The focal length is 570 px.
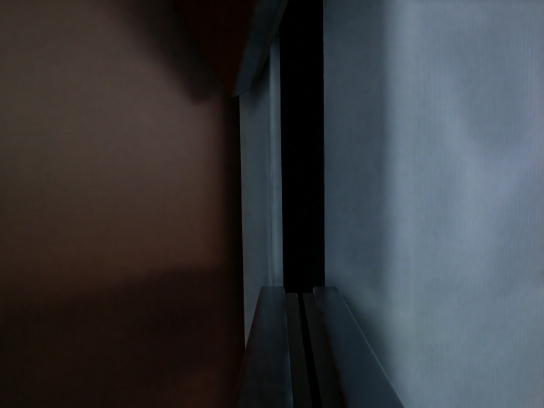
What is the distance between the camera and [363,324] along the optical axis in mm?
94

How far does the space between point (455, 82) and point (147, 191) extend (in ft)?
0.207

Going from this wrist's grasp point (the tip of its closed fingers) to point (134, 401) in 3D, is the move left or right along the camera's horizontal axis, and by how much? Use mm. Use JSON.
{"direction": "left", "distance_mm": 34}

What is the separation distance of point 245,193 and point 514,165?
2.09 inches

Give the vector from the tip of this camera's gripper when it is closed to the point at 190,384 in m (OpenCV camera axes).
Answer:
(-0.023, 0.015, 0.030)

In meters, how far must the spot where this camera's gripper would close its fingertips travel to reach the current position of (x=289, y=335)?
0.023

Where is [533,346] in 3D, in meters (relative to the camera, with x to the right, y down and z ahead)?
(0.054, 0.029, 0.117)

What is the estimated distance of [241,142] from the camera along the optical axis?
12.0 cm

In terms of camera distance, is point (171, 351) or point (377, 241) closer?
point (377, 241)

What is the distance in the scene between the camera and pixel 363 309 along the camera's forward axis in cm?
9.3

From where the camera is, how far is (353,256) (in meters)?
0.093

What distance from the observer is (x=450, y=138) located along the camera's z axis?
9.1 cm

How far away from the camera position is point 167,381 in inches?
4.89

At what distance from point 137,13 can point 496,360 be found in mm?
96

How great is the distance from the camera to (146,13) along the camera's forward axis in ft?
0.369

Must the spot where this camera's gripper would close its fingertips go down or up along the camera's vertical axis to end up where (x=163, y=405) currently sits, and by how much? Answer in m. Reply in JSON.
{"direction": "down", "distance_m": 0.018}

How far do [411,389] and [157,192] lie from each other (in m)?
0.062

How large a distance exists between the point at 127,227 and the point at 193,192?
1.6 cm

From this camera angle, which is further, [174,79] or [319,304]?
[174,79]

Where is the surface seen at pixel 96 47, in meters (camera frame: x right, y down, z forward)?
(-0.034, -0.030, 0.108)

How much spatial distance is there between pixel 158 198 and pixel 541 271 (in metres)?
0.080

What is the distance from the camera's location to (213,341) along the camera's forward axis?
12.8 centimetres

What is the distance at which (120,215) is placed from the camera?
0.376ft

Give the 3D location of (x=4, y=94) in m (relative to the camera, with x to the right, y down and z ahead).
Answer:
(-0.048, -0.020, 0.102)
